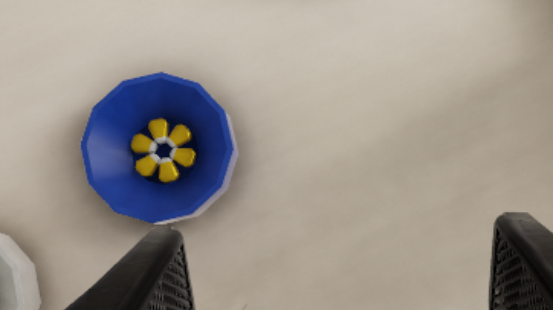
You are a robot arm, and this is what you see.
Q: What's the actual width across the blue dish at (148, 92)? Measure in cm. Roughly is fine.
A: From the image, the width of the blue dish at (148, 92) is estimated at 6 cm.
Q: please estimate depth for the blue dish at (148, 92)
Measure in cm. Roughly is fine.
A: Measured from the camera, the blue dish at (148, 92) is 28 cm away.
